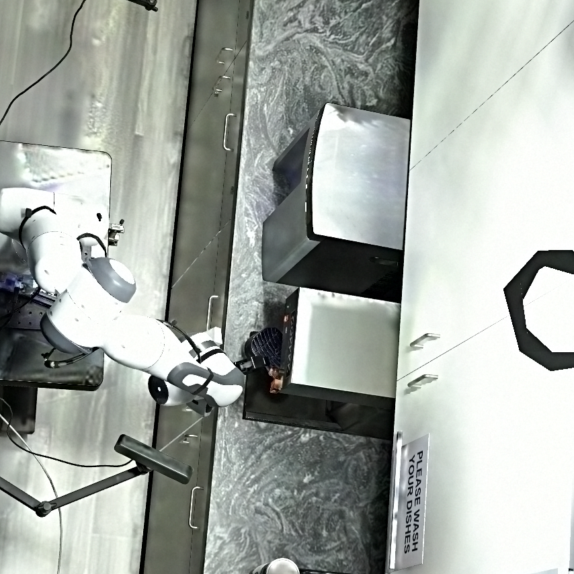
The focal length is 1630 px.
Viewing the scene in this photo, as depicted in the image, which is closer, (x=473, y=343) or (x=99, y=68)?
(x=473, y=343)

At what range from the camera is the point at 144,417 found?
4644 mm

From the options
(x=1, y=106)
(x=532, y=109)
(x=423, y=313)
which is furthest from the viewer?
(x=1, y=106)

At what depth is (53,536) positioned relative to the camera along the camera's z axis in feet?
14.735

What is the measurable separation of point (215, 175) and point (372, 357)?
3.338 feet

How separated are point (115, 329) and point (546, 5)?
41.30 inches

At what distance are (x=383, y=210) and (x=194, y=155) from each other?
116.4 centimetres

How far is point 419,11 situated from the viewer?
3.743 m

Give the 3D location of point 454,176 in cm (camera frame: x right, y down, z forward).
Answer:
(34.4, -22.7, 335.0)

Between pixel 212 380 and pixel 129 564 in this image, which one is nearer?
pixel 212 380

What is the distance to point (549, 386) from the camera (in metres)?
2.744

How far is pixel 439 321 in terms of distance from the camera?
3.304 m

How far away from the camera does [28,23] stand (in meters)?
4.840

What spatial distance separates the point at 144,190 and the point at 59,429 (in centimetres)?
75.7

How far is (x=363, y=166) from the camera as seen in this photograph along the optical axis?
3.663m

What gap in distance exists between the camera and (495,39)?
10.631ft

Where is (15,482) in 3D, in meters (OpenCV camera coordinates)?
(-0.749, 0.541, 4.499)
